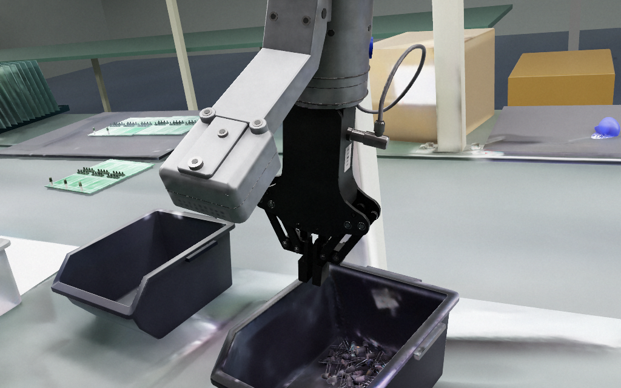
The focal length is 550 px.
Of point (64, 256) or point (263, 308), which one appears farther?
point (64, 256)

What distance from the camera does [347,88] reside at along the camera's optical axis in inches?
13.18

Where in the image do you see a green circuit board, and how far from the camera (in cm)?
[179,128], 129.6 cm

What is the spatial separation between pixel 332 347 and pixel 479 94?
2.354 ft

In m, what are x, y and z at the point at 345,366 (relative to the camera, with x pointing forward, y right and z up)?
(0.448, 0.029, -0.141)

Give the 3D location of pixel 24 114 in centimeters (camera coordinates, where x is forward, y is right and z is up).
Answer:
(153.8, -80.1, 22.3)

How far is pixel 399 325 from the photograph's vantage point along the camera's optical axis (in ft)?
1.48

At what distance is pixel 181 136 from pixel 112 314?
0.77 metres

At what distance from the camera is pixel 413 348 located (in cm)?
36.1

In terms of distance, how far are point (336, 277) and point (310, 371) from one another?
0.269 ft

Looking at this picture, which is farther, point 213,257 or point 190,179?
point 213,257

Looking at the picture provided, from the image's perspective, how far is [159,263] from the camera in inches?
25.65

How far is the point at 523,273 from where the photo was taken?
1.885ft

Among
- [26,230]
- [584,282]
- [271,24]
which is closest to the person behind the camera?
[271,24]

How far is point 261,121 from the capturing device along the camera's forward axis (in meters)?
0.26

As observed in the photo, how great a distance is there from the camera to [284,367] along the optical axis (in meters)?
0.45

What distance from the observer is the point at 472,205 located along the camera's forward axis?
0.74 meters

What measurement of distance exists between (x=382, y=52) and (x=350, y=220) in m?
0.67
